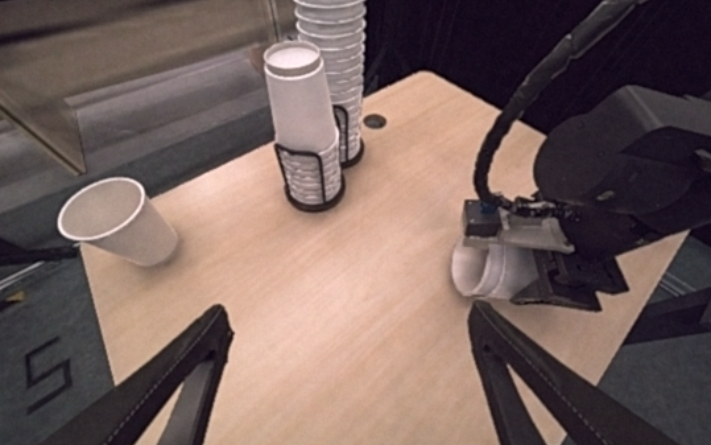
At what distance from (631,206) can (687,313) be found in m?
0.483

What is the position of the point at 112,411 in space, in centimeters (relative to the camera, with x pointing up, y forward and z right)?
(-3.9, 5.5, -5.1)

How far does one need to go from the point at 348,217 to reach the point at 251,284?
0.580 feet

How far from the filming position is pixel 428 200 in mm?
454

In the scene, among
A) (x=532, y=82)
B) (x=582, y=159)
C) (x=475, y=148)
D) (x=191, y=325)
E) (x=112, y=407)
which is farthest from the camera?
(x=475, y=148)

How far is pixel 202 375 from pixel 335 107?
36.4 cm

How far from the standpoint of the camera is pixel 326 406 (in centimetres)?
29.9

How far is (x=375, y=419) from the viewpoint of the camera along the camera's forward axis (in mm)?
295

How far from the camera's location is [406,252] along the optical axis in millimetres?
400

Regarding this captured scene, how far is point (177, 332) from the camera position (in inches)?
13.12

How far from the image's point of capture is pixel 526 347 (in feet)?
0.246

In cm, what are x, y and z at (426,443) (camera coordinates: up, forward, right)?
(-23.0, 28.6, 7.4)

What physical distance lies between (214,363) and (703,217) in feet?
0.974

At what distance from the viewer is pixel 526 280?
0.300 meters

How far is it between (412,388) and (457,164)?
1.241 ft

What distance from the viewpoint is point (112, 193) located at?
0.332 m

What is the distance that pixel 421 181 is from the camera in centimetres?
47.5

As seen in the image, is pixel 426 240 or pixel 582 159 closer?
pixel 582 159

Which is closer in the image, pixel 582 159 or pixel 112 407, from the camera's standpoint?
pixel 112 407

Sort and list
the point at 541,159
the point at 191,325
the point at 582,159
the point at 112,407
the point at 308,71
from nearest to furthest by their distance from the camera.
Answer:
the point at 112,407, the point at 191,325, the point at 582,159, the point at 541,159, the point at 308,71

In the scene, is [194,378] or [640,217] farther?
[640,217]

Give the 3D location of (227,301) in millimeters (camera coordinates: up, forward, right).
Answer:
(-106, 355, -172)

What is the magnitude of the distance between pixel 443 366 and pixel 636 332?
1.612 feet
